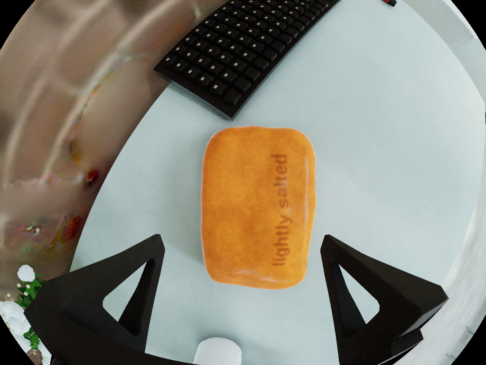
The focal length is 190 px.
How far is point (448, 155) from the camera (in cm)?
20.1
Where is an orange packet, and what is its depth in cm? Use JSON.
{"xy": [247, 246], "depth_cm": 14.0}
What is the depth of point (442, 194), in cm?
20.1
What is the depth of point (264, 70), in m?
0.200
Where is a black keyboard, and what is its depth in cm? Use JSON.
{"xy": [226, 71], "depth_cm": 19.3}
